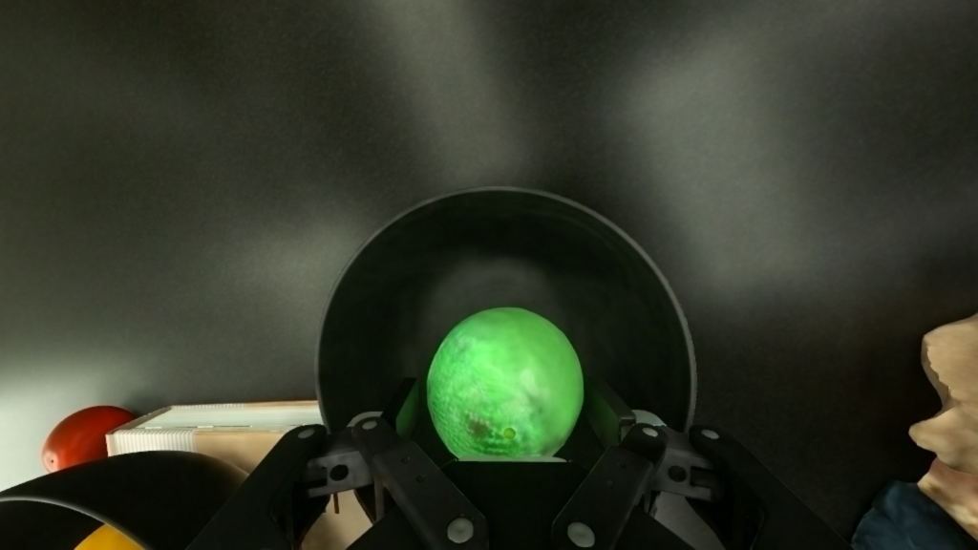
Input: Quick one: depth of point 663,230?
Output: 7.2 inches
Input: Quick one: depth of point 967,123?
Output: 6.4 inches
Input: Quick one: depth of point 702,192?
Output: 7.0 inches
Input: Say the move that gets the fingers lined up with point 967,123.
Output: right by 9.9 inches, up by 5.6 inches
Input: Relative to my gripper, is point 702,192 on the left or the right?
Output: right
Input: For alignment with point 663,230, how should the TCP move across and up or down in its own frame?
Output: right by 3.9 inches, up by 3.4 inches
